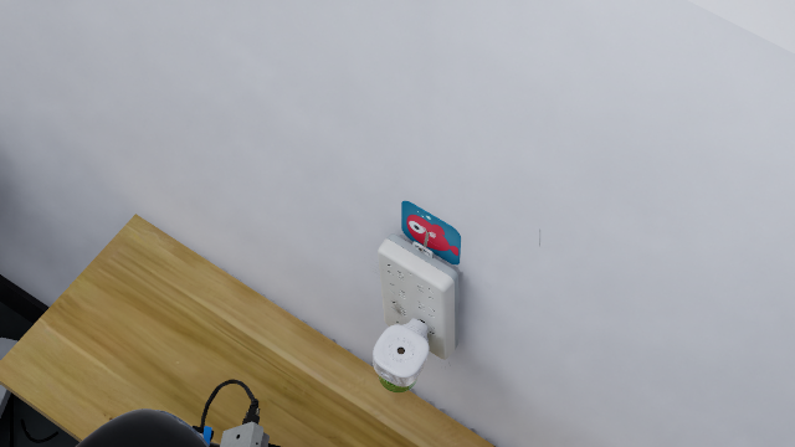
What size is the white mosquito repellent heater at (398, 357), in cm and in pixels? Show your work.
True size ~ 7.5 cm
Edge pixels: (387, 380), (417, 319)
Size in pixels = sqrt((417 - 387)**2 + (380 - 319)**2) = 68 px
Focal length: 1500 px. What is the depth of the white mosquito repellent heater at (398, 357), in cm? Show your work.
Distance from the camera = focal length * true size / size in pixels = 1500 * 7.5 / 68 = 165.4 cm
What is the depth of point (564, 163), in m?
1.312
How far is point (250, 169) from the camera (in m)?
1.716
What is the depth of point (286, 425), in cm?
186.9
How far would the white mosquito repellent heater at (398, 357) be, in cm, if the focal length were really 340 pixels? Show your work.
Distance from the camera = focal length * true size / size in pixels = 340 * 7.5 / 68 = 37.5 cm
